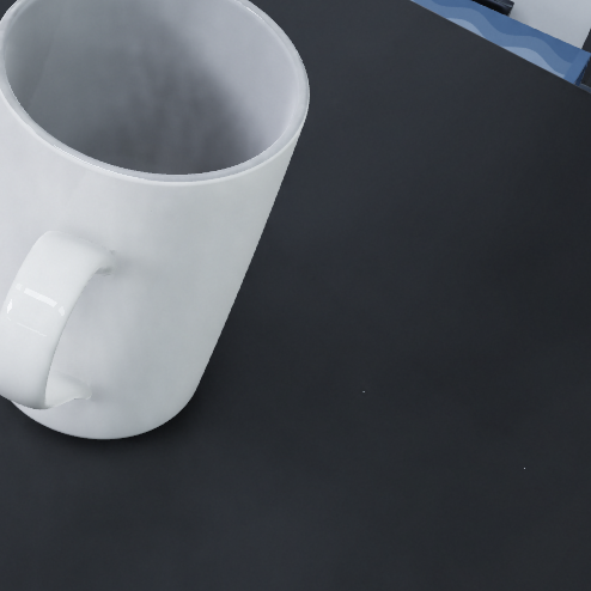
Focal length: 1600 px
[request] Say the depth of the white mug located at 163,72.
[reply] 18.8 in
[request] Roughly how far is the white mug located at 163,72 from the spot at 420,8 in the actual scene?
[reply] 8.8 in
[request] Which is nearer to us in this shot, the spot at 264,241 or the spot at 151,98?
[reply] The spot at 151,98
